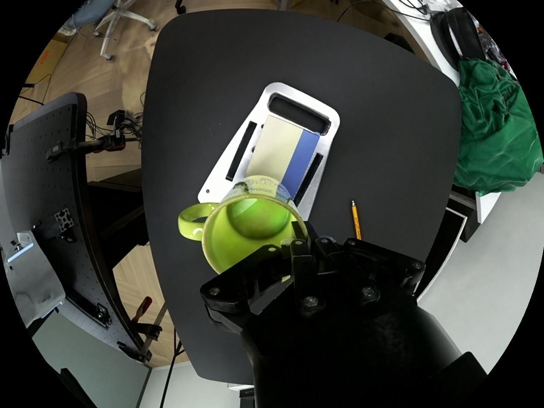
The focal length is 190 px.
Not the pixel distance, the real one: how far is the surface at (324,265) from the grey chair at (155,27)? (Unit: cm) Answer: Measured in 3D, the distance from the surface at (324,265) to the grey chair at (155,27) is 154.0 cm.
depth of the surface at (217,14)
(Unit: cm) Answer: The surface at (217,14) sits 20.7 cm from the camera.
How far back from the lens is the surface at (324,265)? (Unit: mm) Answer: From the lens, the surface at (324,265) is about 109 mm away.
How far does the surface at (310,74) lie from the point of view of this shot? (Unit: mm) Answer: From the lens, the surface at (310,74) is about 255 mm away.
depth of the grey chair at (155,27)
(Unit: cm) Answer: From the viewpoint of this photo, the grey chair at (155,27) is 67.9 cm away.
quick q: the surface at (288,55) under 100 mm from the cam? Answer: No.
